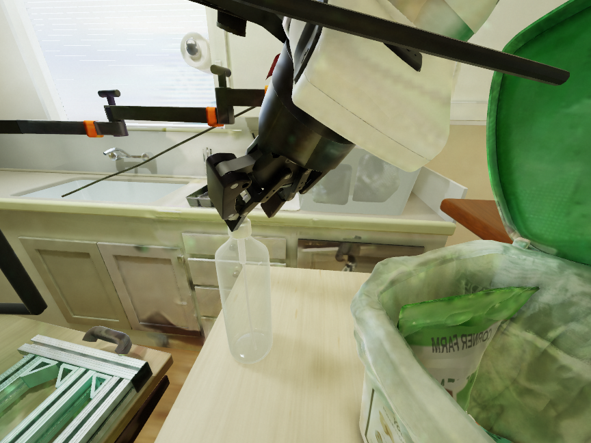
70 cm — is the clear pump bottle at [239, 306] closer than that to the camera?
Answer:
Yes
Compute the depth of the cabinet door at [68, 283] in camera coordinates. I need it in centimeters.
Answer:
120
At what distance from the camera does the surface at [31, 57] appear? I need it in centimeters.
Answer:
127
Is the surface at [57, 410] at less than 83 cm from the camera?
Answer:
Yes
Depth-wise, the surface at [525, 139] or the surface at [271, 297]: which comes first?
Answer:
surface at [525, 139]
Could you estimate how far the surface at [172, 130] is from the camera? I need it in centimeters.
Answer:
132
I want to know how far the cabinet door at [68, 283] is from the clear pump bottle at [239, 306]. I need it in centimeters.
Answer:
144
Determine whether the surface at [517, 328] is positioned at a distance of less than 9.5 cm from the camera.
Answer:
No
